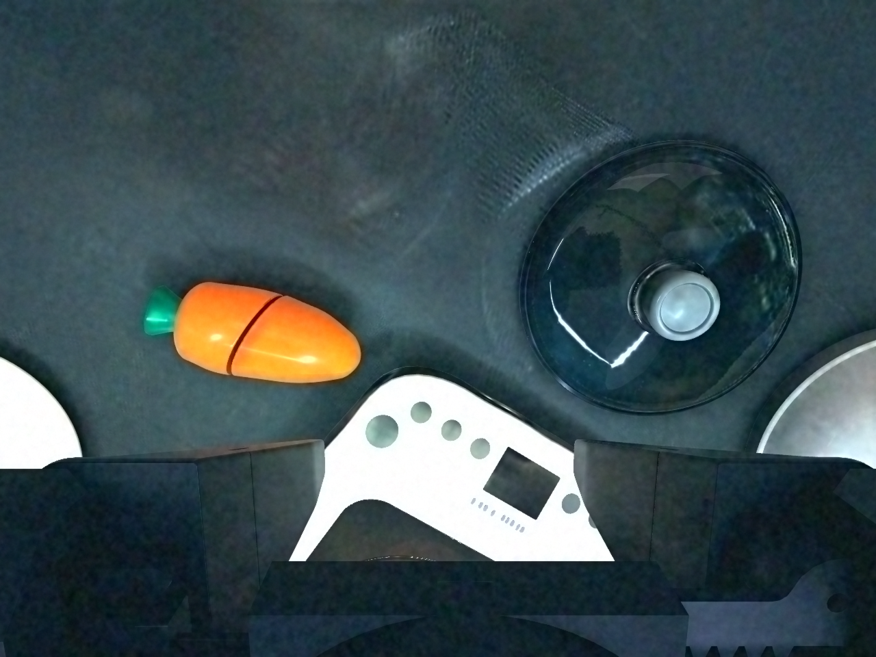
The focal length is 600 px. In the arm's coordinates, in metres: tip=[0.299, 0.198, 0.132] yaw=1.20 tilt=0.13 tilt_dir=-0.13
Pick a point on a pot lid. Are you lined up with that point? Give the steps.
Pot lid: at (714, 250)
Where the gripper would land: (439, 342)
Gap right in the image ~ 0.106 m
Gap up in the image ~ 0.043 m
Image right, in the arm's axes = (cos(yaw), sin(yaw)) = (cos(1.20), sin(1.20)) = (0.362, 0.932)
Image up, in the arm's axes = (-sin(yaw), cos(yaw)) = (-0.932, 0.362)
Move = gap right * image right + gap up * image up = 0.106 * (0.362, 0.932) + 0.043 * (-0.932, 0.362) = (-0.002, 0.114) m
New position = tip + move = (0.299, 0.198) + (-0.002, 0.114) = (0.297, 0.312) m
Length of the move = sqrt((-0.002)**2 + 0.114**2) = 0.114 m
Lined up (within 0.02 m)? 0.114 >= 0.02, so no
